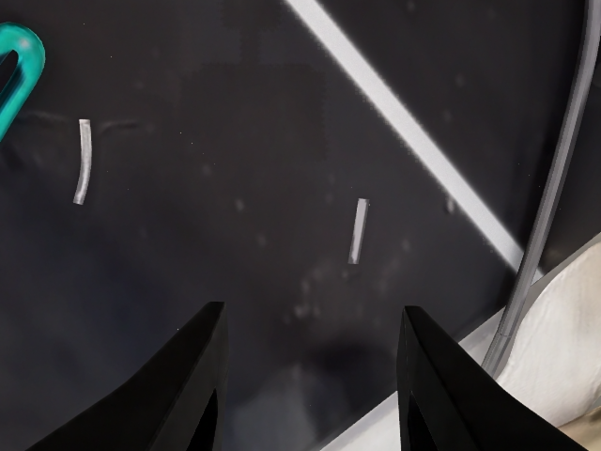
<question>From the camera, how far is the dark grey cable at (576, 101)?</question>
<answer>about 25.0 cm</answer>
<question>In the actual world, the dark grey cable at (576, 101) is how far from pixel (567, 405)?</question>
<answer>about 14.0 cm</answer>
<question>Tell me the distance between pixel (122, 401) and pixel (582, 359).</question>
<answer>about 26.0 cm</answer>
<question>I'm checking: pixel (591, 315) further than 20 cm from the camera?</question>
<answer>yes</answer>
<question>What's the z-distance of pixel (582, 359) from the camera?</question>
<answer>about 29.3 cm</answer>
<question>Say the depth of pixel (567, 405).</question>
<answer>about 30.7 cm</answer>
